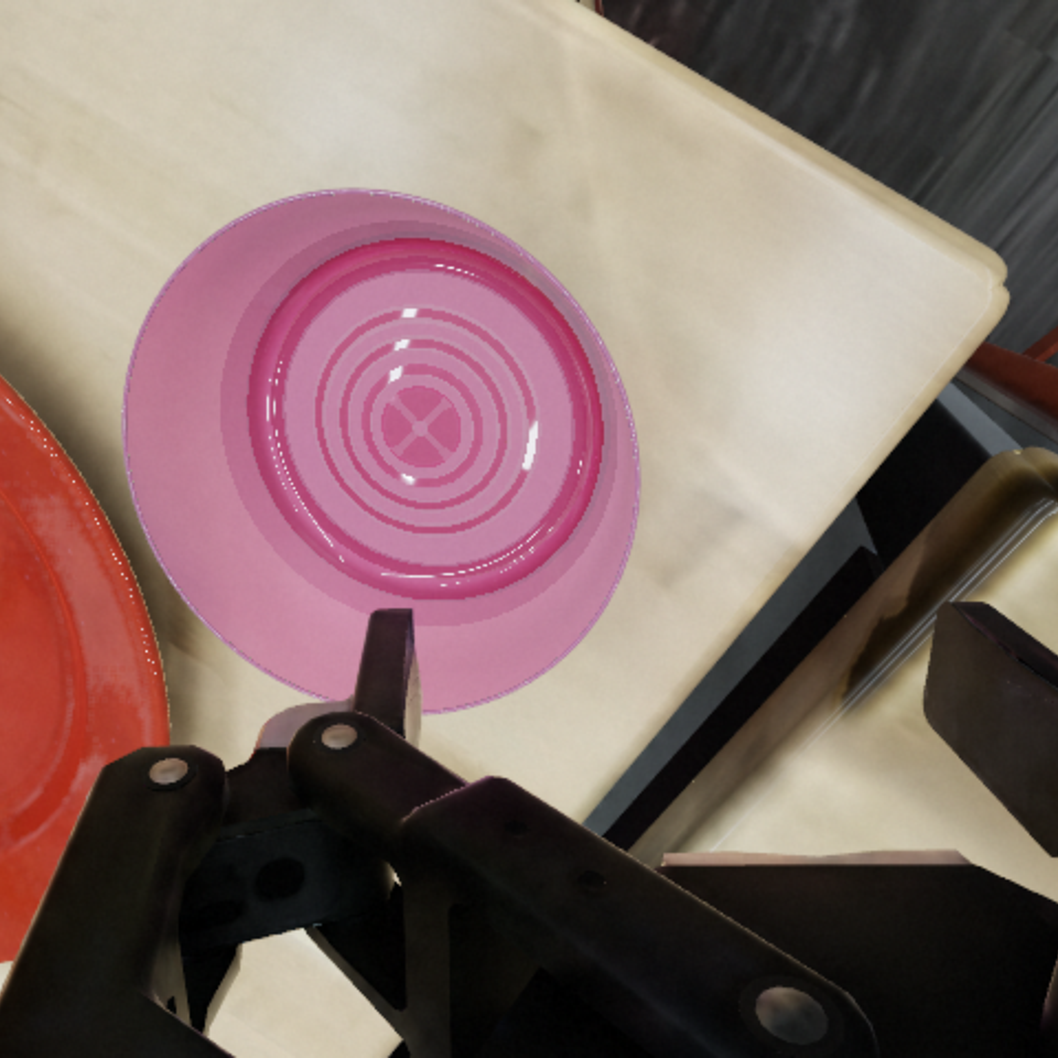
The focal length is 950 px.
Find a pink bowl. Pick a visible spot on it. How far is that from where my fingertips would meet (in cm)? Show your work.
Where the fingertips would meet: at (654, 625), depth ≈ 16.7 cm
Pink bowl: at (400, 364), depth ≈ 24.1 cm
Forward = object depth − fingertip depth = 24.1 − 16.7 = 7.4 cm
Right of the fingertips ≈ -4.8 cm
Down from the fingertips ≈ -5.9 cm
Straight-line distance = √(forward² + right² + down²) = √(7.4² + (-4.8)² + (-5.9)²) = 10.6 cm
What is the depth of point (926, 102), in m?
0.989
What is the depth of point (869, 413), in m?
0.218
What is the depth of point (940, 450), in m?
0.338
